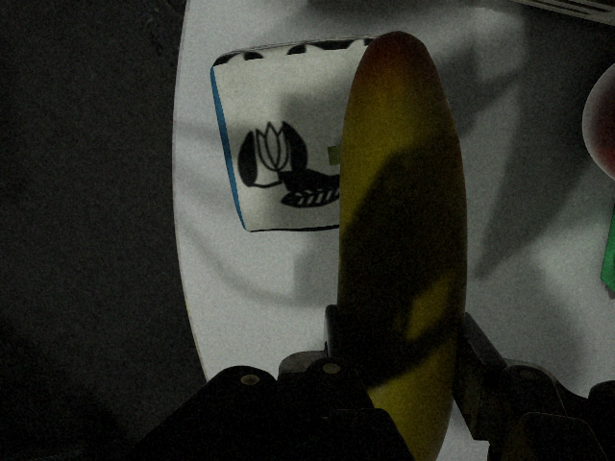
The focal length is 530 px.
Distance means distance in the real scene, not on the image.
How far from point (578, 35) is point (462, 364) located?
8.74 inches

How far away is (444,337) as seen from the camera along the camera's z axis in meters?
0.150

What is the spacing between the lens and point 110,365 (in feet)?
4.115

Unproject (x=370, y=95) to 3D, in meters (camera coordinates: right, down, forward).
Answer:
(0.018, -0.038, 0.148)

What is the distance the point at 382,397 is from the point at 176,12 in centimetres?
98.8

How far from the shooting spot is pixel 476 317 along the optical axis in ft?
1.129

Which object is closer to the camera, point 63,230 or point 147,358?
point 63,230

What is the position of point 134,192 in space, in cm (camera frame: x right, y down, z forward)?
(-36.1, -7.9, 110.9)

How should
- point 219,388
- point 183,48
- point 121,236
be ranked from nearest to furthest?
point 219,388 < point 183,48 < point 121,236

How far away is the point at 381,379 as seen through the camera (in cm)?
14.9

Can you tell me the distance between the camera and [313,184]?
0.239 metres

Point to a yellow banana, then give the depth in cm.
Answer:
[379, 181], 14.3 cm

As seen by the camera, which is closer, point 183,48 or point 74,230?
point 183,48

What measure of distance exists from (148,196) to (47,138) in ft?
0.756

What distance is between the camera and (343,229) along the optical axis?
0.152m

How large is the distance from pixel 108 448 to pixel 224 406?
141.9 centimetres

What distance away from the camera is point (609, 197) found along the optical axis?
31.3 centimetres

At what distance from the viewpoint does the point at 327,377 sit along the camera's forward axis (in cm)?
11.8
